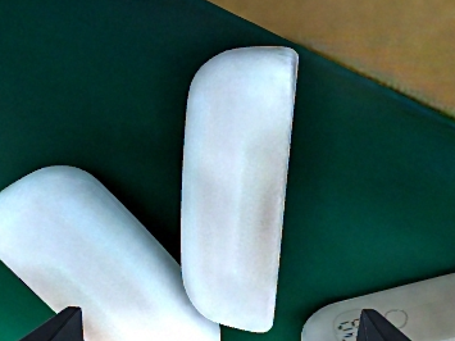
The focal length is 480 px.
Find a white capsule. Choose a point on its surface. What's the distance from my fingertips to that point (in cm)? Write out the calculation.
Where the fingertips would meet: pixel (220, 330), depth ~ 10.9 cm
White capsule: pixel (231, 151), depth ~ 15.8 cm
Forward = object depth - fingertip depth = 15.8 - 10.9 = 4.9 cm
Right of the fingertips ~ 0.0 cm
Down from the fingertips ~ -3.7 cm
Distance = sqrt(forward**2 + right**2 + down**2) = sqrt(4.9**2 + 0.0**2 + (-3.7)**2) = 6.1 cm
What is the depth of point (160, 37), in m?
0.182
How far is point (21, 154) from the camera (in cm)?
19.5
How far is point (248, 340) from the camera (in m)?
0.219
